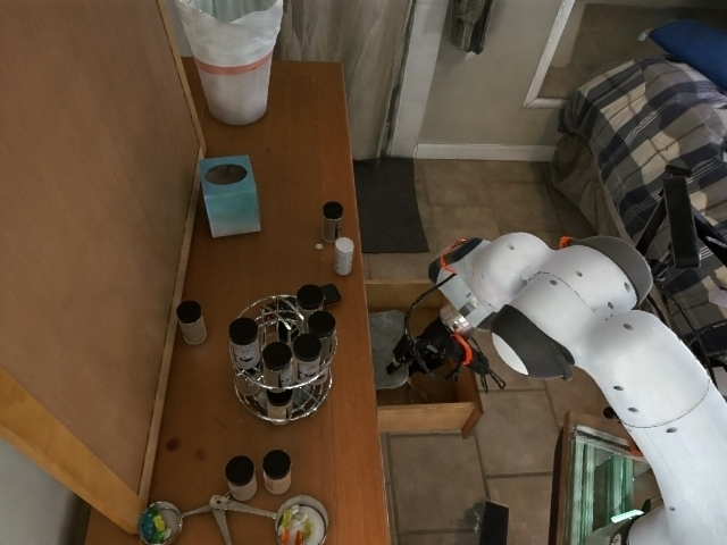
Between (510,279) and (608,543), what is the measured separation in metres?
0.483

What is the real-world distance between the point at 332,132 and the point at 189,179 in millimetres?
432

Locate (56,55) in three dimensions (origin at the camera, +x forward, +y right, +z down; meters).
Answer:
(0.705, -0.376, -0.266)

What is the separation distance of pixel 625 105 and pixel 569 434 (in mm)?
1616

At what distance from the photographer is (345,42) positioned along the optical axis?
225.2 cm

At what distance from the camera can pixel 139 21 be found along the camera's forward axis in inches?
39.78

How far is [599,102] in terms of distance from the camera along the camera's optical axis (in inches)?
94.17

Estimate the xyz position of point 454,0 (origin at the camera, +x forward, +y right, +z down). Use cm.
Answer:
(215.9, 34.2, -101.8)

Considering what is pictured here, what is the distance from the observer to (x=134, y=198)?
94.7cm

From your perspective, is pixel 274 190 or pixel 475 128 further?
pixel 475 128

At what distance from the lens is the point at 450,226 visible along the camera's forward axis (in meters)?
2.572

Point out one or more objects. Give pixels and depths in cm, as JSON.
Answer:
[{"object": "small round metal container", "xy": [320, 530], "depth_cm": 93.3}, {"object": "spice jar", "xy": [248, 350], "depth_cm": 88.9}, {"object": "blue tissue box", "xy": [222, 176], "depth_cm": 129.8}]

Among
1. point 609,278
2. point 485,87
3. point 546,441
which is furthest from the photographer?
point 485,87

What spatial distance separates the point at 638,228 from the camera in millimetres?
2067

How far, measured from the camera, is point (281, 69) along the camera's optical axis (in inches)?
66.66

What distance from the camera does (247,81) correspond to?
1.410 meters

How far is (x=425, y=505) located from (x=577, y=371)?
0.793 meters

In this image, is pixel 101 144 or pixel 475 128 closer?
pixel 101 144
